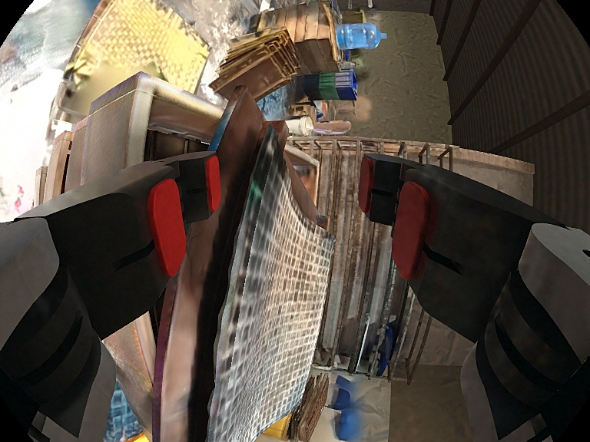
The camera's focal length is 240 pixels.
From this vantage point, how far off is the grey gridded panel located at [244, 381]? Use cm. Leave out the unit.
23.3
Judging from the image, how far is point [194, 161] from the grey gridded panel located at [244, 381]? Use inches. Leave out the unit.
10.0
